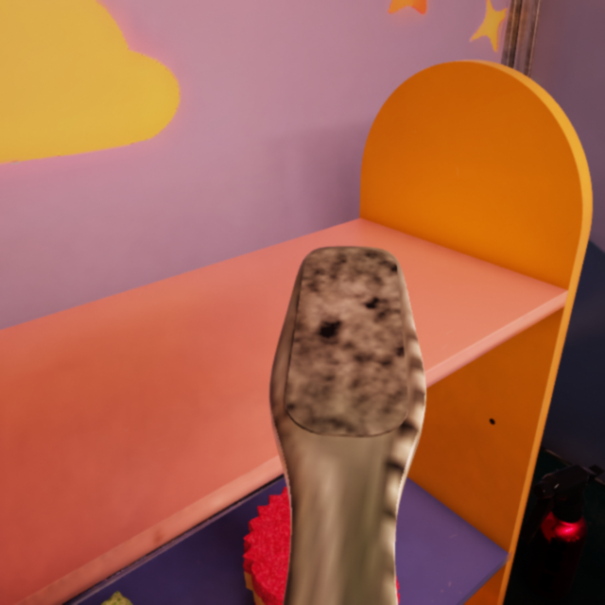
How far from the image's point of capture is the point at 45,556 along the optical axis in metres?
0.201

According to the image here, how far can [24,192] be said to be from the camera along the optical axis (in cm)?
42.0

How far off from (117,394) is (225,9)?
34.0 cm

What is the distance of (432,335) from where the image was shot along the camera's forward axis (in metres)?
0.327

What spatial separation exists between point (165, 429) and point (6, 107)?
27.6 centimetres

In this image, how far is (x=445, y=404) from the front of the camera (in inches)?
19.60

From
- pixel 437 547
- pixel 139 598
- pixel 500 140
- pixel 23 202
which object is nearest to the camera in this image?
pixel 500 140

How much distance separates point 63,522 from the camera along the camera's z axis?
0.214 m

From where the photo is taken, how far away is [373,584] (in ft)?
0.331

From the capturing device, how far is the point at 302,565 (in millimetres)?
104

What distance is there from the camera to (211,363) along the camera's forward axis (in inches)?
12.09

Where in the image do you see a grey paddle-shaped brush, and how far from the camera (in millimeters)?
(352,482), 118 millimeters

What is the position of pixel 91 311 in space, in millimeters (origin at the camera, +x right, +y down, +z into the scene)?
(-137, 6, 363)

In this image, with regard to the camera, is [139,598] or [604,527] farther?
[604,527]

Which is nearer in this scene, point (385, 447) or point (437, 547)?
point (385, 447)

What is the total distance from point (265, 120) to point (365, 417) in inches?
17.75

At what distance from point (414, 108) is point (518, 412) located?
247mm

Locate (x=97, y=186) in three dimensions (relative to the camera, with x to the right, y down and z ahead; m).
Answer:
(-0.165, -0.094, 0.453)

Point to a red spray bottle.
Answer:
[561, 543]
